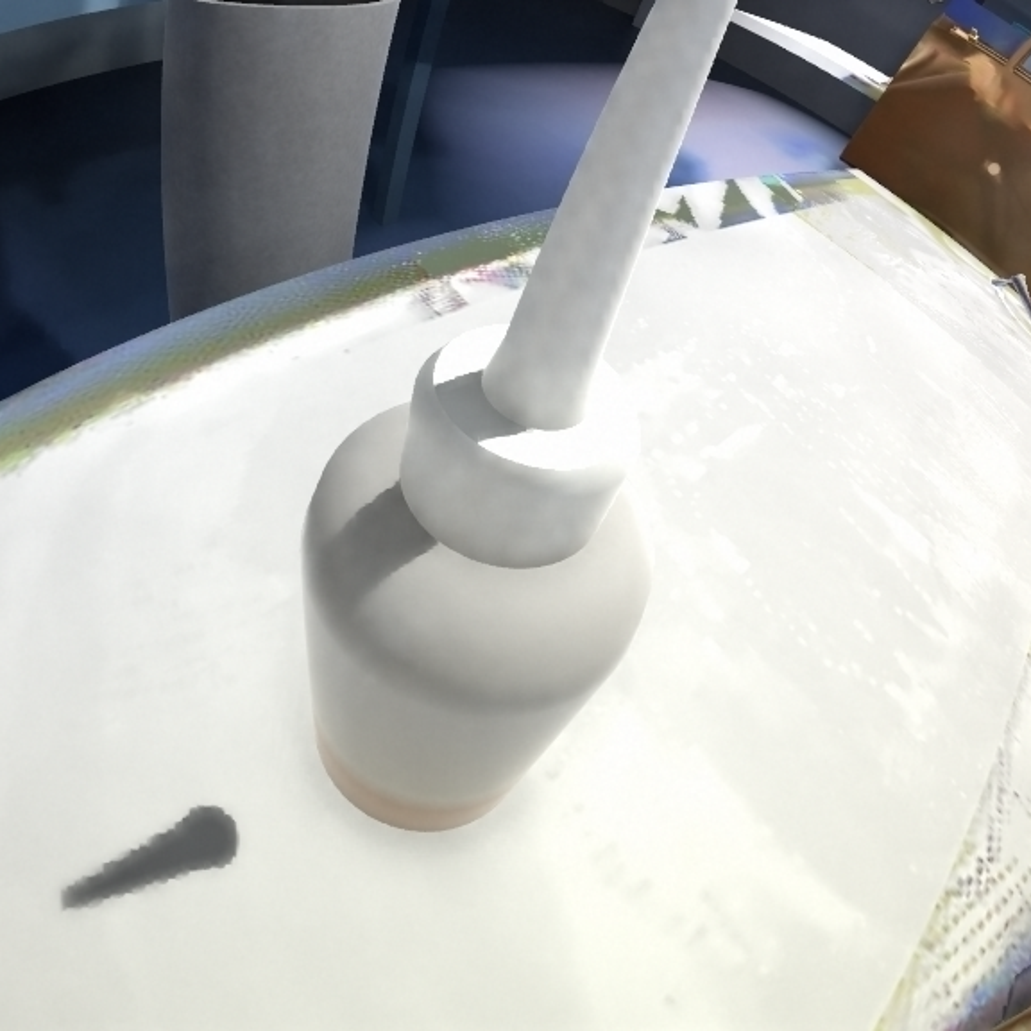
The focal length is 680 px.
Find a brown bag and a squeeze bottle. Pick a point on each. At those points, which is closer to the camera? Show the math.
Brown bag: pixel (1017, 167), depth ≈ 65.1 cm
Squeeze bottle: pixel (466, 688), depth ≈ 8.3 cm
Comparison: 8.3 < 65.1
Closer: squeeze bottle
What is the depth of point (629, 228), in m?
0.06
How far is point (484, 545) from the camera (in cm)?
8.0
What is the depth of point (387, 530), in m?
0.08
